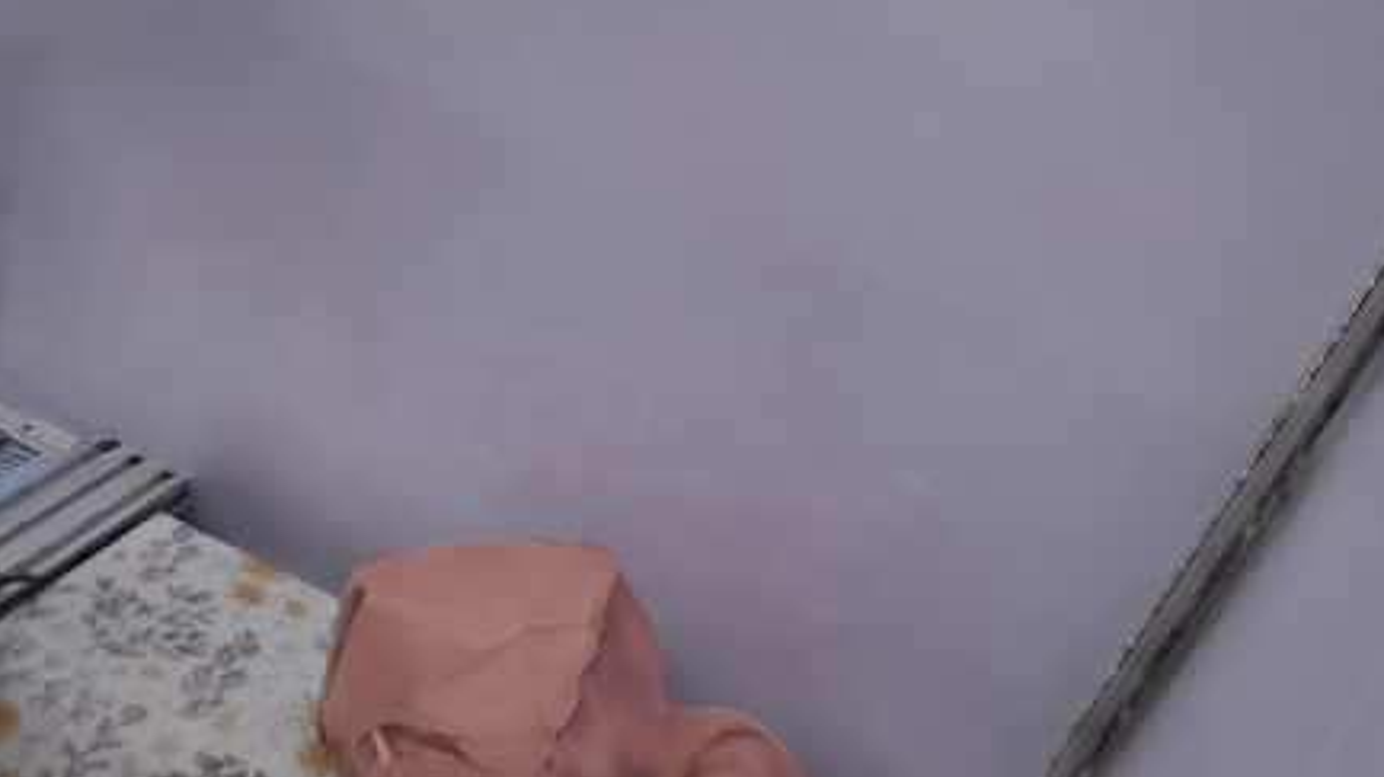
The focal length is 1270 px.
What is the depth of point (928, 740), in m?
0.970
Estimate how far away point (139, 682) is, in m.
0.848
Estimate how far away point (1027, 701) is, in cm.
93.6
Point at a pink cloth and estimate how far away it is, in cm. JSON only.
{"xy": [471, 701], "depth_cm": 63.2}
